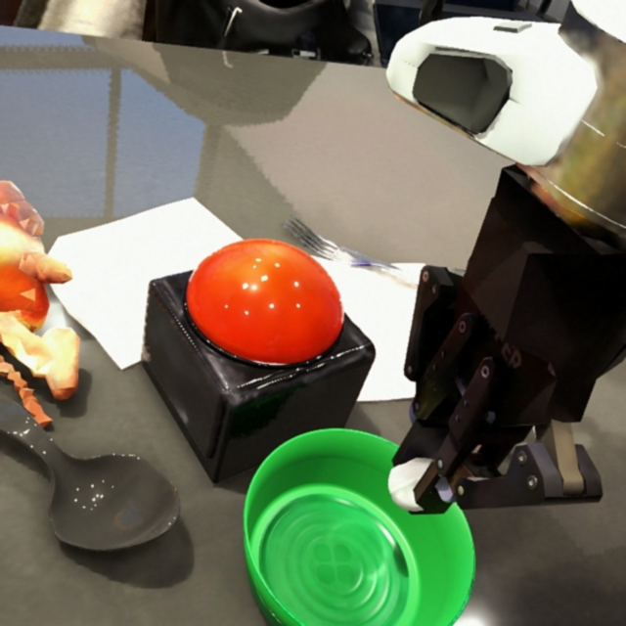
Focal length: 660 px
**Question:** What's the depth of the spot at (378, 306) in this frame? Reply in plain English.
**Answer:** Roughly 0.53 m.

**Question:** how far apart the black square box @ (245, 387) and the dark grey serving utensil @ (125, 511)
Reply in plain English.
**Answer:** I'd say 0.09 m.

**Question:** Can you tell if the silver fork @ (343, 256) is closer to the camera than the dark grey serving utensil @ (125, 511)? (yes/no)
**Answer:** no

**Question:** Find the depth of the black square box @ (245, 387). Reply in plain English.
**Answer:** Looks like 0.33 m.

